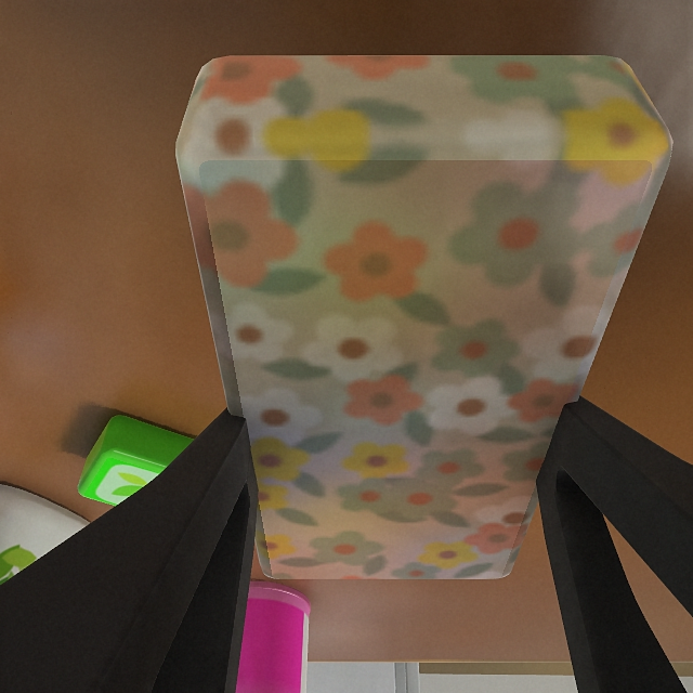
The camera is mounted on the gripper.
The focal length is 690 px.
The small floral box at (363, 340) lies at roughly 0.093 m from the camera.
Pixel (550, 413) lies at roughly 0.104 m from the camera.
Pixel (128, 580) lies at roughly 0.063 m from the camera.
Pixel (127, 194) lies at roughly 0.239 m from the camera.
Pixel (325, 271) lies at roughly 0.084 m from the camera.
Pixel (52, 252) lies at roughly 0.258 m from the camera.
The distance between the lens and pixel (46, 90) is 0.211 m.
